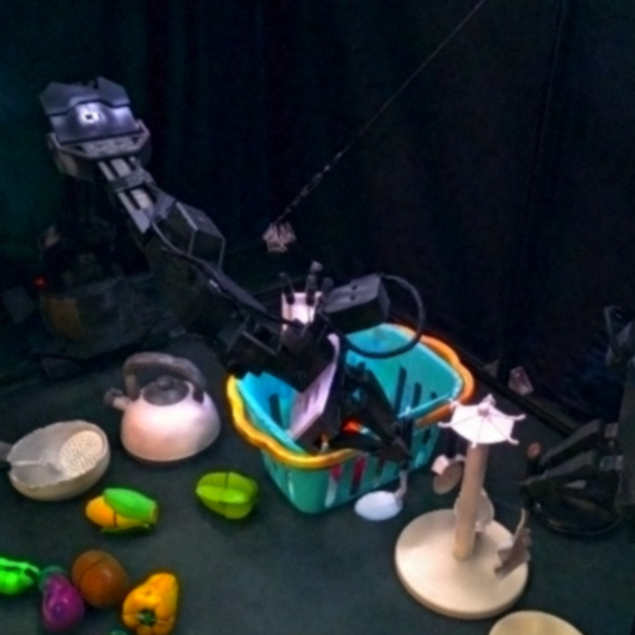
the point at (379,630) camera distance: 28.2 inches.
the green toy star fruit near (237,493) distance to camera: 32.5 inches.
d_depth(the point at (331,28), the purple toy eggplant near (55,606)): 17.7 inches.
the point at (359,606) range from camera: 29.1 inches.
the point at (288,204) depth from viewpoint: 56.0 inches.
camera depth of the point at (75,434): 36.5 inches.
